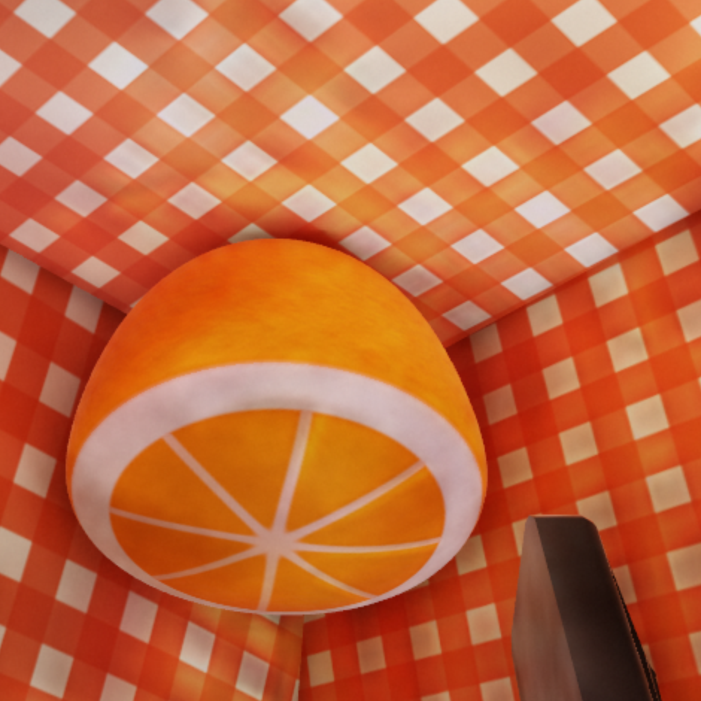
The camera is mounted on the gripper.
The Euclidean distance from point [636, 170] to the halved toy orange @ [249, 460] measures 6.2 cm.
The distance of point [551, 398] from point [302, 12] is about 6.4 cm.
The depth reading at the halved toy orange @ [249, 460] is 13.9 cm.
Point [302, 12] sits 13.8 cm from the camera.
